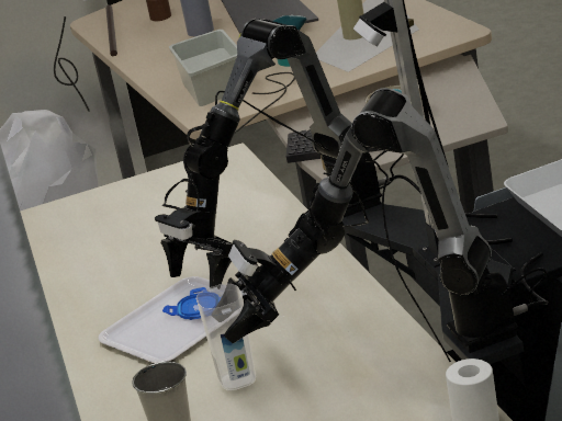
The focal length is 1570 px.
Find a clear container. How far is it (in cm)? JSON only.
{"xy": [218, 305], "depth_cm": 263.9}
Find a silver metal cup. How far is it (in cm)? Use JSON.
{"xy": [160, 401], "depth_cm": 247.3}
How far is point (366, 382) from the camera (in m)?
2.609
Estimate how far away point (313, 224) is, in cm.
256.5
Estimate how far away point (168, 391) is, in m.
2.467
